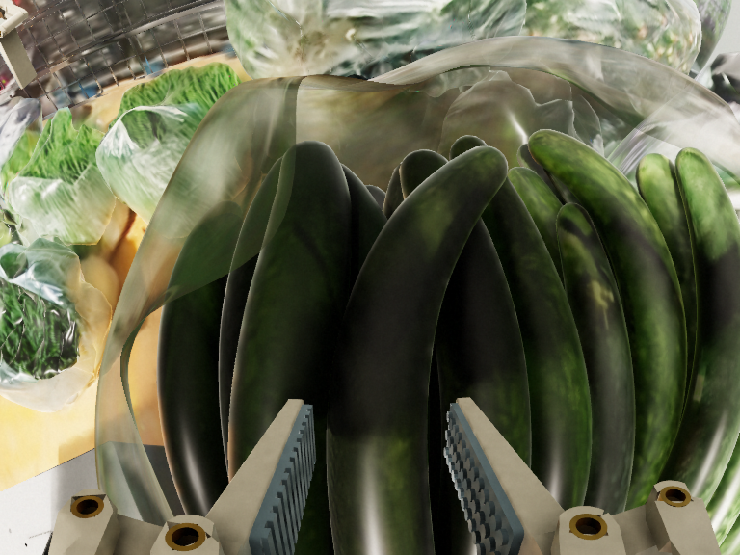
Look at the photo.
lateral correction for point column 550, row 483: Right
lateral correction for point column 551, row 186: Right
point column 388, row 383 along-axis distance ahead of gripper: 1.3cm
